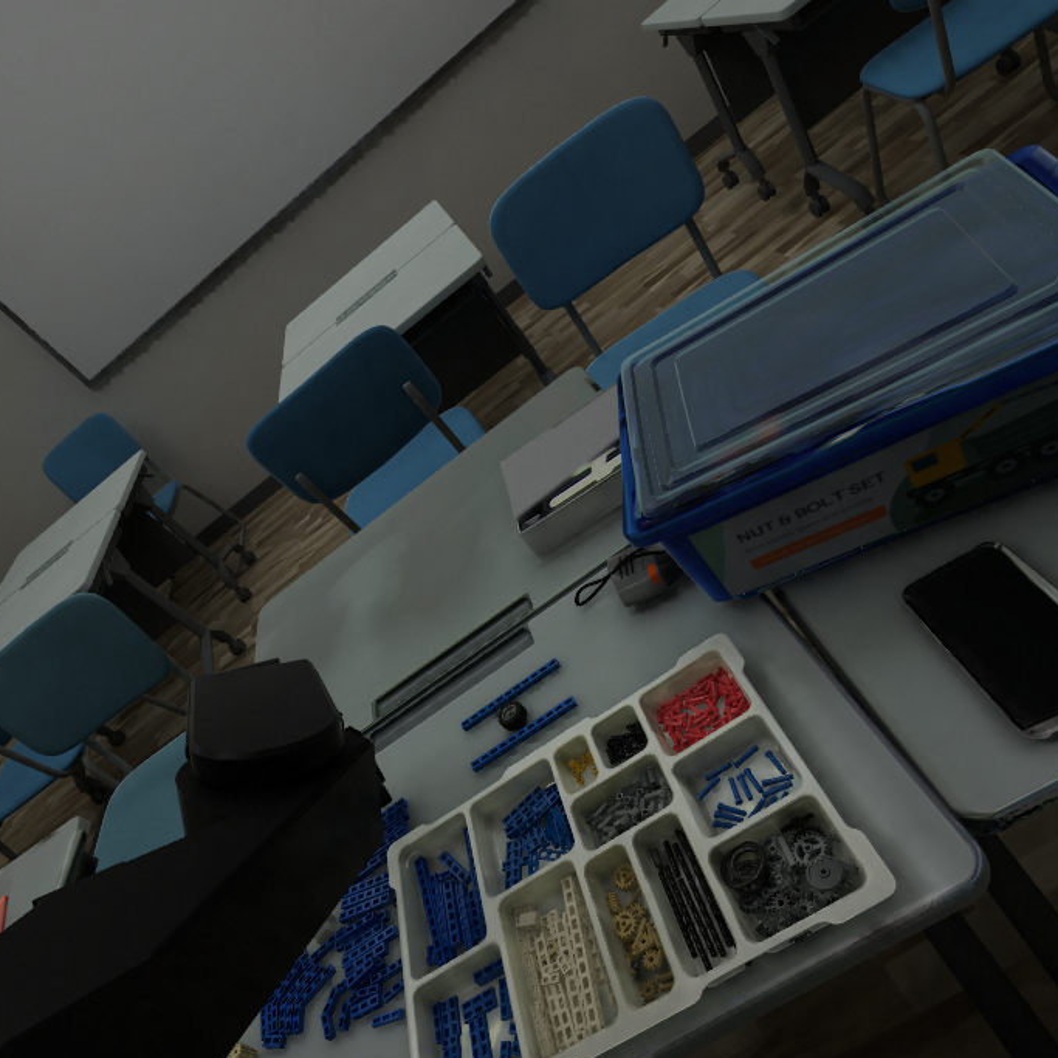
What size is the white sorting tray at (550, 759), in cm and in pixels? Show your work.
True span ≈ 37.7 cm
Opposite edges: (404, 982), (805, 764)
Span in pixels = √((805 − 404)² + (982 − 764)²) = 456 px
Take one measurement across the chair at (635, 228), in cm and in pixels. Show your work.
True span ≈ 40.4 cm
Opposite edges: (533, 301), (702, 181)
Span in pixels = √((702 − 533)² + (301 − 181)²) = 207 px
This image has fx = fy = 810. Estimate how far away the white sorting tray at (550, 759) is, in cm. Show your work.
Distance from the camera = focal length × true span / span in pixels = 810 × 37.7 / 456 = 67.0 cm
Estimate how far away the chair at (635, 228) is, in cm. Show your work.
Distance from the camera = focal length × true span / span in pixels = 810 × 40.4 / 207 = 158.1 cm
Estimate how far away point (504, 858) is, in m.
0.732
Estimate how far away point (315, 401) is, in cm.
164.3
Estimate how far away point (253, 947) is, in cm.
33.6
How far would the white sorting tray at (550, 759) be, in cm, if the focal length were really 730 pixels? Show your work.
Distance from the camera = focal length × true span / span in pixels = 730 × 37.7 / 456 = 60.4 cm
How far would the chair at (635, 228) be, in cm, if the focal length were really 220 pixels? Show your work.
Distance from the camera = focal length × true span / span in pixels = 220 × 40.4 / 207 = 42.9 cm
